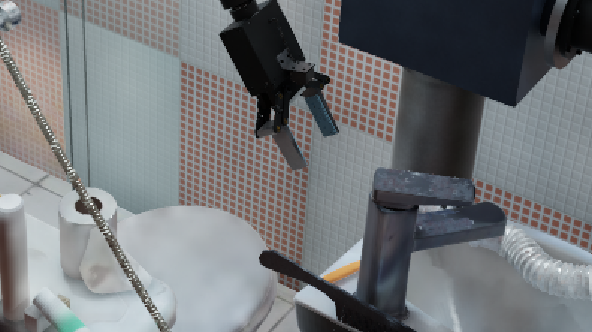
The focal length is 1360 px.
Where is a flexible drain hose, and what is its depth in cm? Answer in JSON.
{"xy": [544, 266], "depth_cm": 171.8}
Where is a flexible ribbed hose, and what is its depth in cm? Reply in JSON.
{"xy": [163, 328], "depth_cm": 191.3}
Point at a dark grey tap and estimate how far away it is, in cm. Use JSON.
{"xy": [389, 275], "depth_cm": 161.6}
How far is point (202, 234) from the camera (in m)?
2.75
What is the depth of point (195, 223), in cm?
278.1
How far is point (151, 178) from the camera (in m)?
3.45
